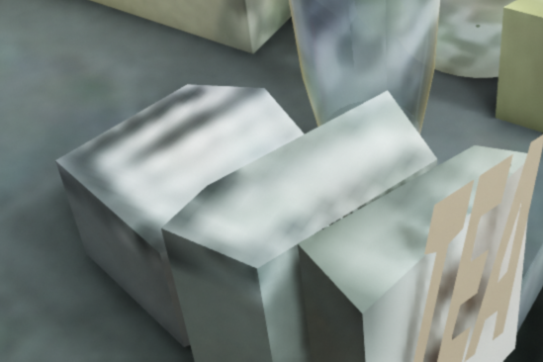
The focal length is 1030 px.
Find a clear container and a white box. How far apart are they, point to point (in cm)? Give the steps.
Clear container: pixel (350, 31), depth ~ 44.1 cm
White box: pixel (402, 237), depth ~ 32.6 cm
Difference in the image plane ~ 7.7 cm
Depth difference = 44.1 - 32.6 = 11.5 cm
Total distance = sqrt(difference in the image plane**2 + depth difference**2) = sqrt(7.7**2 + 11.5**2) = 13.8 cm
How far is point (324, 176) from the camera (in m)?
0.364
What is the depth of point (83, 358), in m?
0.435
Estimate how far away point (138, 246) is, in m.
0.412
